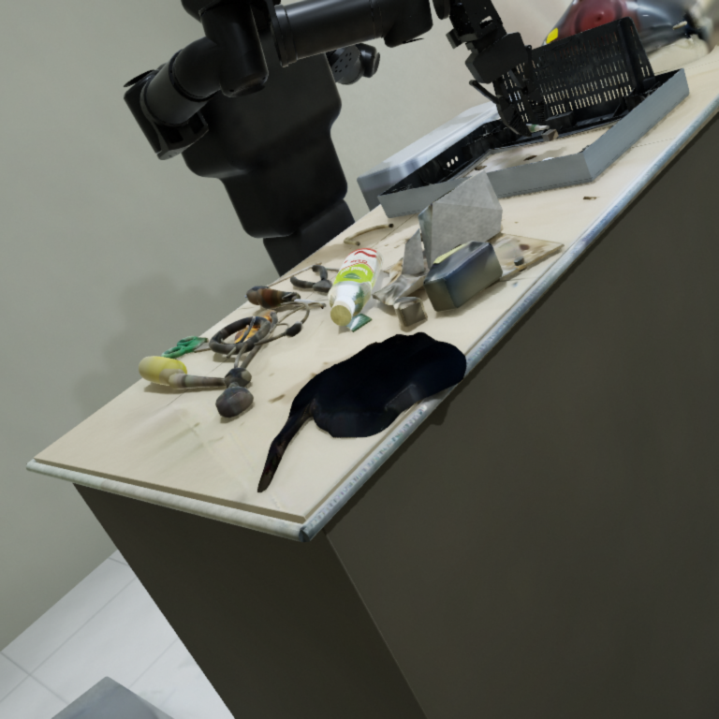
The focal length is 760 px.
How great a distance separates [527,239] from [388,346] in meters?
0.247

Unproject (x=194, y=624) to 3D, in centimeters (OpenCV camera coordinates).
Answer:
(-21.8, 35.0, 100.5)

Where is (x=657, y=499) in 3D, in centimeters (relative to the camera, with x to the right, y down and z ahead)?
(40.0, 18.8, 102.2)

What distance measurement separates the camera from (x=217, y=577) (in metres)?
0.838

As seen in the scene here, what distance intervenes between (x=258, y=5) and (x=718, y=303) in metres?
0.828

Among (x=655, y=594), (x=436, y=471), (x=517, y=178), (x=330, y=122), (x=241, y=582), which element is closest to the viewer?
(x=436, y=471)

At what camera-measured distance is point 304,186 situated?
5.113 ft

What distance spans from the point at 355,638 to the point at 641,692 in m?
0.501

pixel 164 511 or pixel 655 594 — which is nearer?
pixel 164 511

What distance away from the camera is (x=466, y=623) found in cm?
73.8

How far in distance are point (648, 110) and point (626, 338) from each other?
375 mm

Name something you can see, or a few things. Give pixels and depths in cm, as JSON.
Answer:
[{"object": "green handled scissors", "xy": [191, 344], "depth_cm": 110.2}, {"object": "yellow handled screwdriver", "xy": [159, 366], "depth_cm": 98.3}, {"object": "hand gel bottle", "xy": [363, 263], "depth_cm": 99.8}]

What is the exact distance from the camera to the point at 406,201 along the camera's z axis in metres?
1.254

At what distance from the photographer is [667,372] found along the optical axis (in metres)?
1.046

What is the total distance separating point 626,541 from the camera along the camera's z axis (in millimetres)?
962

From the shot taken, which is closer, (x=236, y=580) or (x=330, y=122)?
(x=236, y=580)

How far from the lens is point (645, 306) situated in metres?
1.003

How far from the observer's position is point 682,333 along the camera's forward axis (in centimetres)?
108.0
